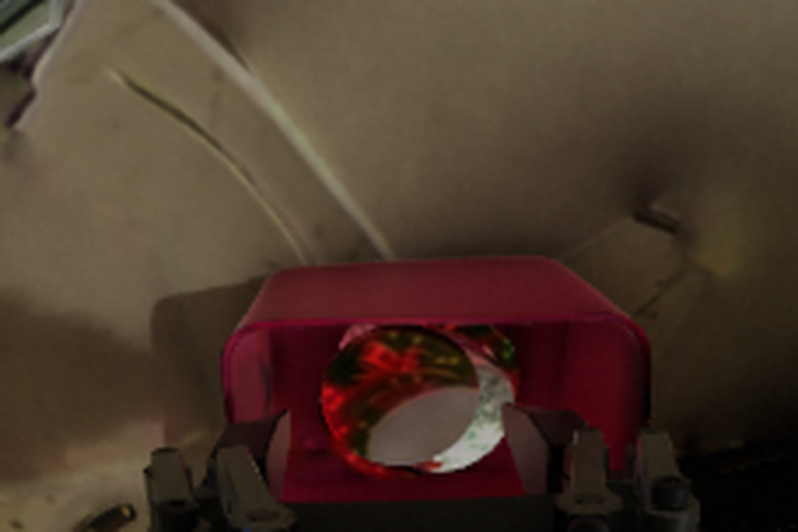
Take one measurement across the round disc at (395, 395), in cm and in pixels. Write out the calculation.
Physical span ≈ 5.2 cm
Edge pixels: (322, 395), (478, 395)
Span in pixels = 478 − 322 = 156 px
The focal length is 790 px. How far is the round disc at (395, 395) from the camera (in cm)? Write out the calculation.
Depth = focal length × physical span ÷ span in pixels = 790 × 5.2 ÷ 156 = 26.3 cm
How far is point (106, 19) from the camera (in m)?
0.26
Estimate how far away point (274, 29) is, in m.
0.26
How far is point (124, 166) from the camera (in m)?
0.27
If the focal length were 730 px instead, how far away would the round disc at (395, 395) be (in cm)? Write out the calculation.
Depth = focal length × physical span ÷ span in pixels = 730 × 5.2 ÷ 156 = 24.3 cm
